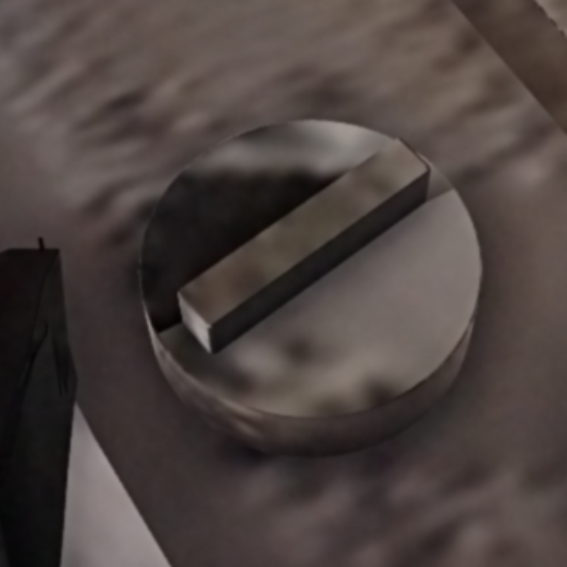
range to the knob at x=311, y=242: 0.15 m
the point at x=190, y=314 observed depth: 0.15 m
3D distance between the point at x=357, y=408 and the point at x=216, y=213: 0.03 m
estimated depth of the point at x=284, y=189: 0.17 m
